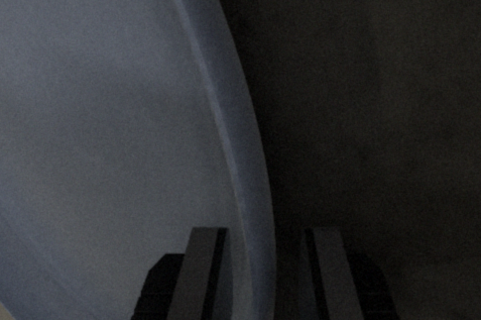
Relative to the gripper, is the spot at pixel <135, 118> on the left? Write 1 for yes and 0 for no. Answer: 1
Give the lateral move that would center the gripper on the spot at pixel <309, 67>. Answer: Right by 0.8 centimeters.
how far is the spot at pixel <32, 232> off the gripper centerline, left or right? Answer: Left by 11.4 centimeters.
